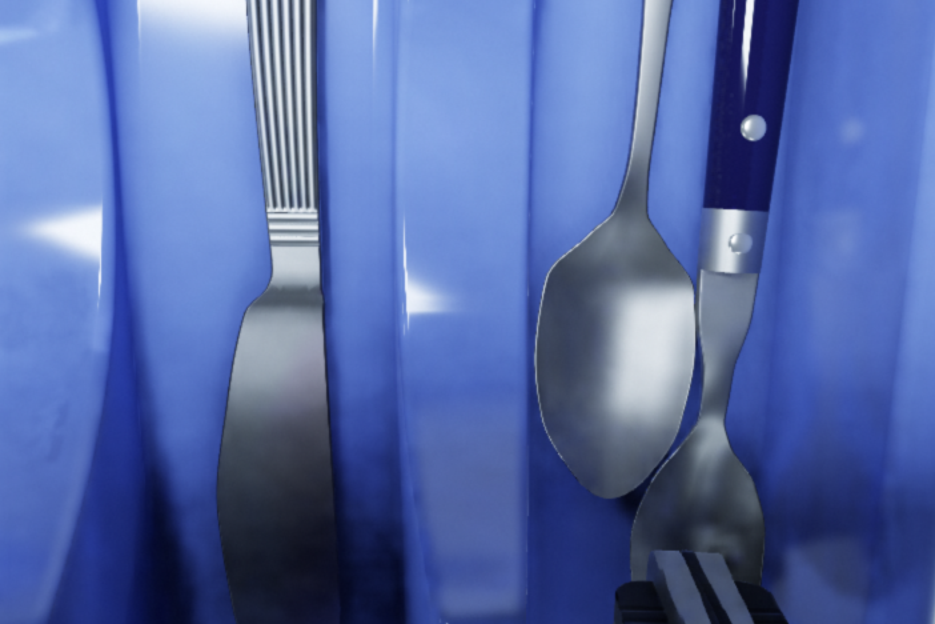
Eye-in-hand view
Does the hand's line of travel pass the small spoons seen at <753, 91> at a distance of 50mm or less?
nope
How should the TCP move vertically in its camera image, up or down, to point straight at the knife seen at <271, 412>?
up
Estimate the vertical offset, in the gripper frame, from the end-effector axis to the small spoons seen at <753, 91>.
up: 83mm
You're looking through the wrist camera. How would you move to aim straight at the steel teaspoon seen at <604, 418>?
left: 12mm and up: 28mm
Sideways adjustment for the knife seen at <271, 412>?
left: 70mm
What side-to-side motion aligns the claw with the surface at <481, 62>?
left: 33mm
